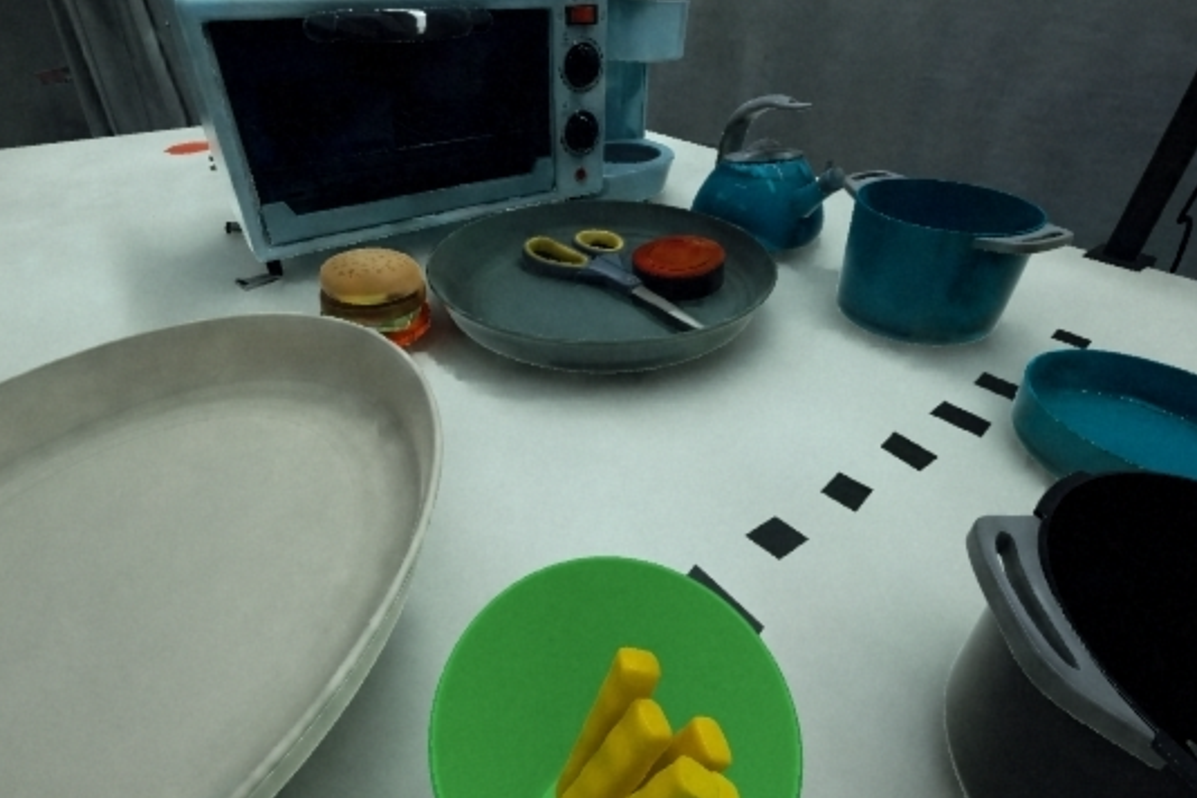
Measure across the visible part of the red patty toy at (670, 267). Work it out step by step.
Actual span ≈ 6.7 cm
Opposite edges: (632, 267), (723, 267)
Span in pixels = 723 - 632 = 91 px
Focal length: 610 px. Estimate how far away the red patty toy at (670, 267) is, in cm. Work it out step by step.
Distance = focal length × actual span / span in pixels = 610 × 6.7 / 91 = 44.9 cm
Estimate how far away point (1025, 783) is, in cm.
15.1
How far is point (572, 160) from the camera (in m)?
0.564
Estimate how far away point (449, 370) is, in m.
0.382
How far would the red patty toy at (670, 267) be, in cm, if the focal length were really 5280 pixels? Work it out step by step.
Distance = focal length × actual span / span in pixels = 5280 × 6.7 / 91 = 388.7 cm
